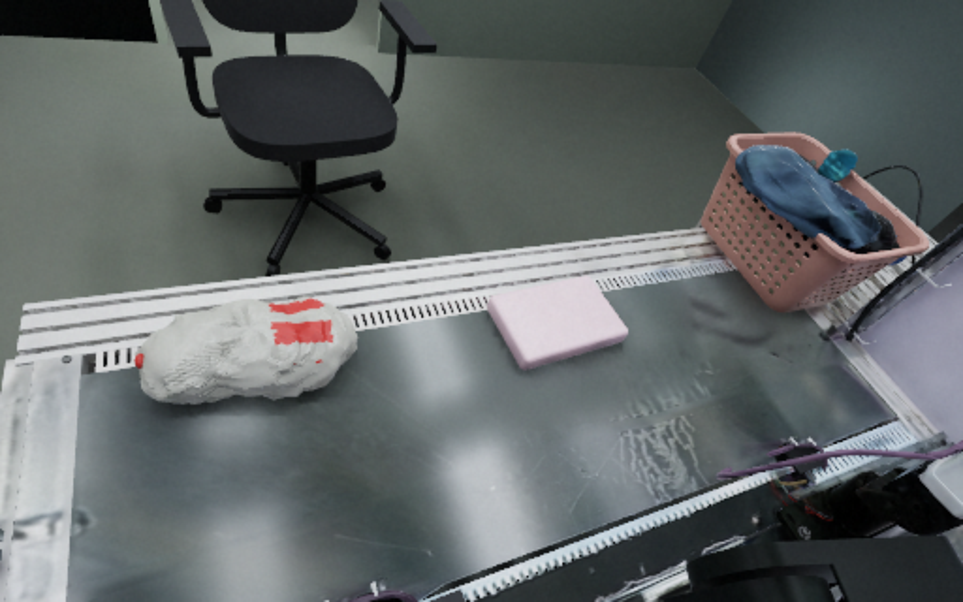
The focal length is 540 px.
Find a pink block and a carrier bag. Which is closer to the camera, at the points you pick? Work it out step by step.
Pink block: at (570, 313), depth: about 81.6 cm
Carrier bag: at (241, 354), depth: about 59.5 cm
Compare the depths: 59.5 < 81.6
Closer: carrier bag
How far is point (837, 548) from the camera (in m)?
0.246
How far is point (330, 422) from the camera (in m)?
0.648
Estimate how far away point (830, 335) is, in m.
0.972
